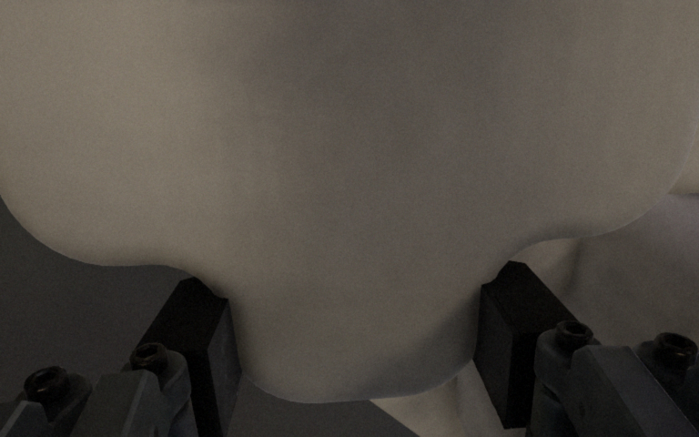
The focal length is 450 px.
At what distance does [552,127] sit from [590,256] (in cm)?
7.9

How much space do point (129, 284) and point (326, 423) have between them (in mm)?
429

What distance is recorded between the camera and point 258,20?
73mm

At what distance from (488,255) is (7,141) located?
0.290ft

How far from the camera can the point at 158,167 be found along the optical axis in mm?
80

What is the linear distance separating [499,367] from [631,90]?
0.179 ft

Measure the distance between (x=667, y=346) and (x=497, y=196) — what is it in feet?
0.115

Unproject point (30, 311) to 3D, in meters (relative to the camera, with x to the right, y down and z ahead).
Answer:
(-0.517, 0.151, 0.735)

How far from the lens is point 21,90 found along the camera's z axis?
0.074 metres

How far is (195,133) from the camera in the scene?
7.8 cm

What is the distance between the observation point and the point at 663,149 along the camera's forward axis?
84 mm

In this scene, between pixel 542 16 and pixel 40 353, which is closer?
pixel 542 16

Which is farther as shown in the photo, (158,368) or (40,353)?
(40,353)

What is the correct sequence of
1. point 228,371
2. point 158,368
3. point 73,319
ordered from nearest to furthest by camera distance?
point 158,368
point 228,371
point 73,319

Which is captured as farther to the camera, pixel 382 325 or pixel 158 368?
pixel 382 325

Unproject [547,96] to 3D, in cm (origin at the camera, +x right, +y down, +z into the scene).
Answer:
(3.5, -2.1, 7.9)

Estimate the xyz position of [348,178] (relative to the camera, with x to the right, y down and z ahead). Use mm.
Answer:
(0, -7, 82)

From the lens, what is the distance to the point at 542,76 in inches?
3.07

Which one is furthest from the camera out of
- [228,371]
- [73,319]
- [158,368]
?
[73,319]

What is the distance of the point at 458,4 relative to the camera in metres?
0.073

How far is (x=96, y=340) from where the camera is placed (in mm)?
759

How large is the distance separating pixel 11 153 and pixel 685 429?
10.2 cm

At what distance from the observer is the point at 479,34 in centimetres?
7.5
